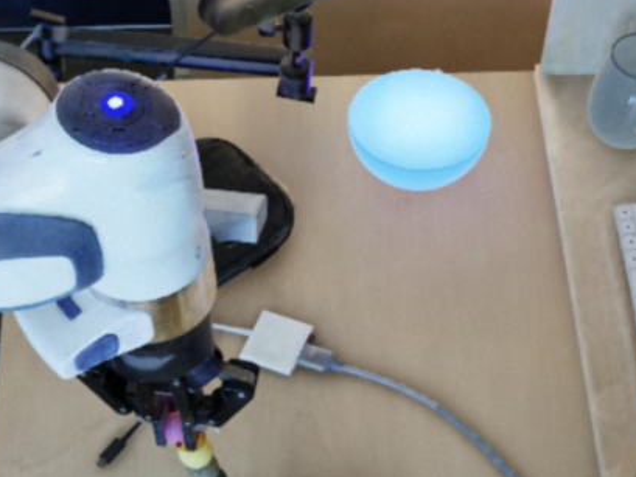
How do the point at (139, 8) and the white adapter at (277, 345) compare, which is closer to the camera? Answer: white adapter at (277, 345)
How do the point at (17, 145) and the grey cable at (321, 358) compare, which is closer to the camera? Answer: point at (17, 145)
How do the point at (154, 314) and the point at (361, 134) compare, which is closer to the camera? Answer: point at (154, 314)
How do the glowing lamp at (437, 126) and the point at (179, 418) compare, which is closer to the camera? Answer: point at (179, 418)
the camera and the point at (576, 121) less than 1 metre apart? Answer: no
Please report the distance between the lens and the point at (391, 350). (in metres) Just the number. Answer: 1.5
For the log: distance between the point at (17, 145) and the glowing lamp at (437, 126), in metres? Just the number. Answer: 0.7
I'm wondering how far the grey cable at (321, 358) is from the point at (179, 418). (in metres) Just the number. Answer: 0.3
